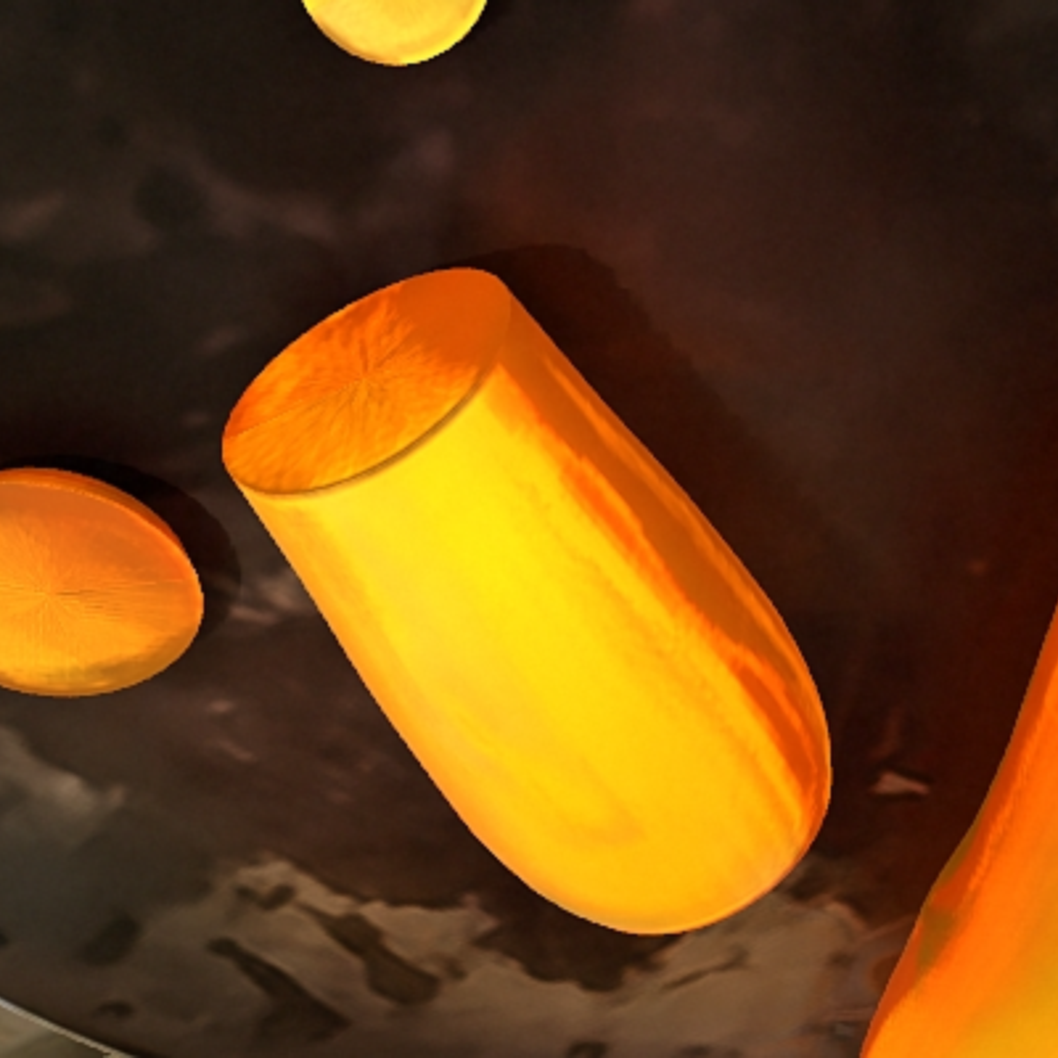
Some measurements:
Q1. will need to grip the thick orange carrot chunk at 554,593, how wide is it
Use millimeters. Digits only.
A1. 51

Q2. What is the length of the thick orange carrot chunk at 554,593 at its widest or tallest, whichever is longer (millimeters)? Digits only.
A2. 102

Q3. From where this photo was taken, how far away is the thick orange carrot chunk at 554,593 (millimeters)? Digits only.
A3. 241

